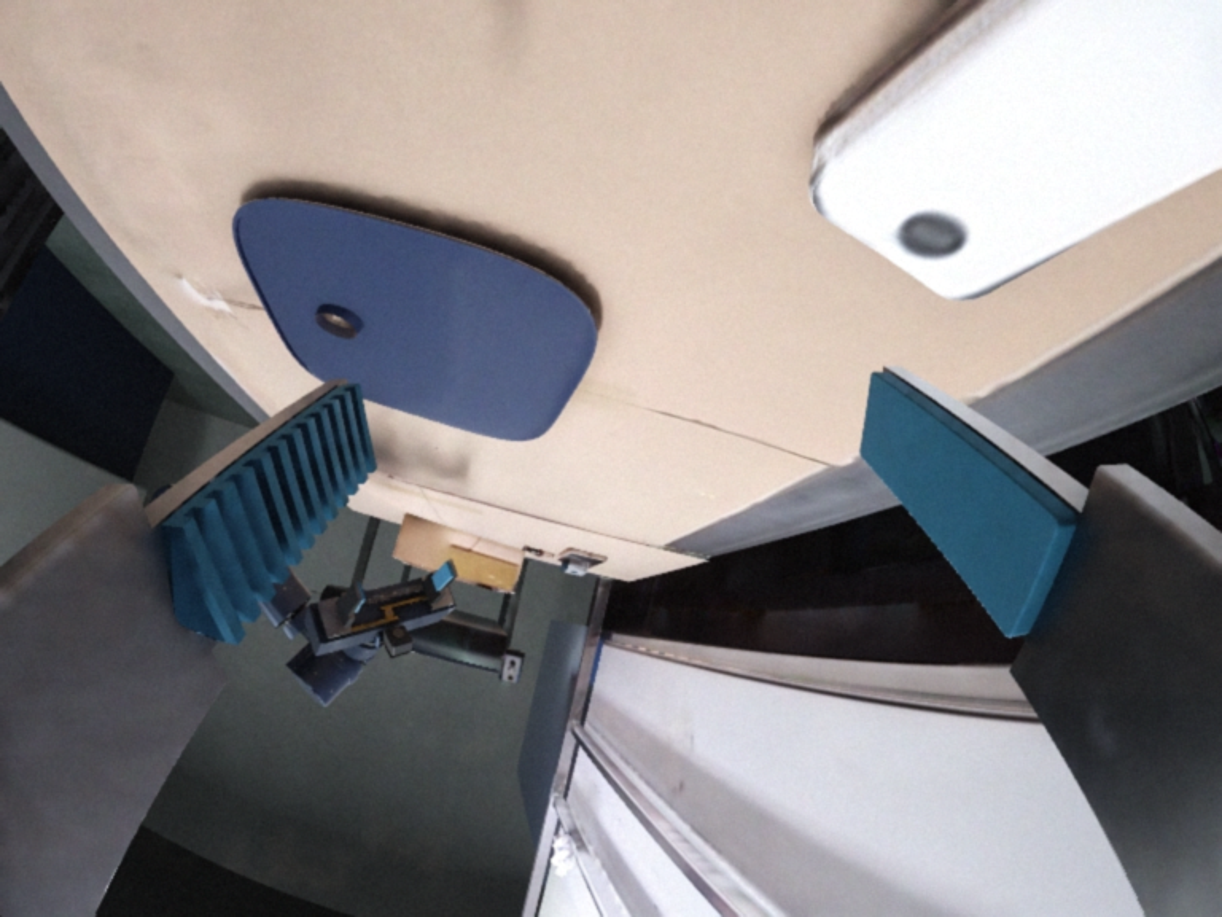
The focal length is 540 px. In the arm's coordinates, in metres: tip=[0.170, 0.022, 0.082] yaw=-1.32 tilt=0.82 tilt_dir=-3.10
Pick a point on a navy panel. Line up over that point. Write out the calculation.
Navy panel: pixel (451, 298)
Where the gripper would land: (694, 71)
Offset right in the picture ≈ -0.110 m
Offset up in the picture ≈ -0.131 m
Picture right, in the arm's axes = (cos(yaw), sin(yaw)) = (cos(-1.32), sin(-1.32)) = (0.248, -0.969)
Picture up, in the arm's axes = (-sin(yaw), cos(yaw)) = (0.969, 0.248)
Move = offset right × picture right + offset up × picture up = -0.110 × (0.248, -0.969) + (-0.131) × (0.969, 0.248) = (-0.154, 0.074) m
Goal = tip + move = (0.170, 0.022) + (-0.154, 0.074) = (0.016, 0.096) m
Length of the move = √((-0.154)² + 0.074²) = 0.171 m
Lined up to begin with (within 0.02 m)? 0.171 ≥ 0.02, so no
